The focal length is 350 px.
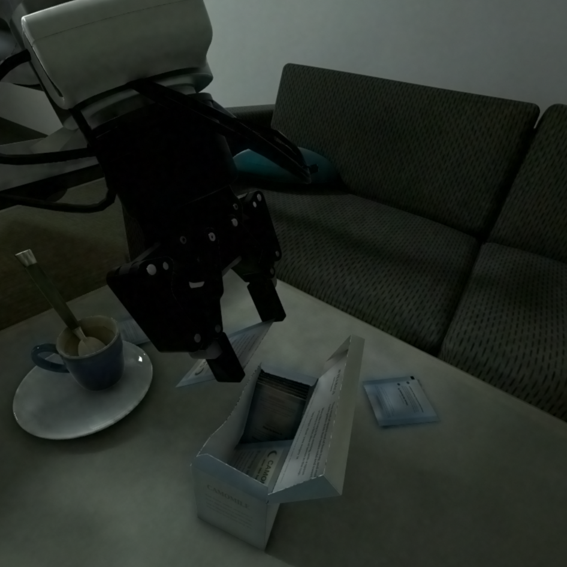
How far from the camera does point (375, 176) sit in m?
1.04

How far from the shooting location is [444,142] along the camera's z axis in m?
0.94

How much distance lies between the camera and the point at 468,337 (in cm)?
60.2

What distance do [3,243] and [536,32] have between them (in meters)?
2.03

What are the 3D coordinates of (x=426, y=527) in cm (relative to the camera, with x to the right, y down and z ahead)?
(13.6, 23.2, 33.4)

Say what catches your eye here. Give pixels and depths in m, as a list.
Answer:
- tea sachet (409, 406): 0.442 m
- spoon (33, 265): 0.381 m
- blue cup (102, 373): 0.392 m

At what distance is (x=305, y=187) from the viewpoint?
42.85 inches

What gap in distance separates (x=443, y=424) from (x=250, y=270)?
12.92 inches

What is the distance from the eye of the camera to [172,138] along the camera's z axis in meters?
0.18

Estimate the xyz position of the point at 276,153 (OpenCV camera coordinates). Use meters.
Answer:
(-0.004, -0.073, 0.195)

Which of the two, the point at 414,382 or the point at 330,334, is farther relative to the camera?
the point at 330,334

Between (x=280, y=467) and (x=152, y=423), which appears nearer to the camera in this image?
(x=280, y=467)

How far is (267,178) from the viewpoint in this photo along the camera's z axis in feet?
3.30

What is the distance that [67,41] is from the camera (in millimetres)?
120

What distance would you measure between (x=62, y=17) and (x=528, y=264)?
99.6cm

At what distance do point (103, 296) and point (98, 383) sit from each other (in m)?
0.21

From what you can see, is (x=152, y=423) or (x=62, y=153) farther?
(x=152, y=423)

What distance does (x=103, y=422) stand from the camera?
0.38 meters
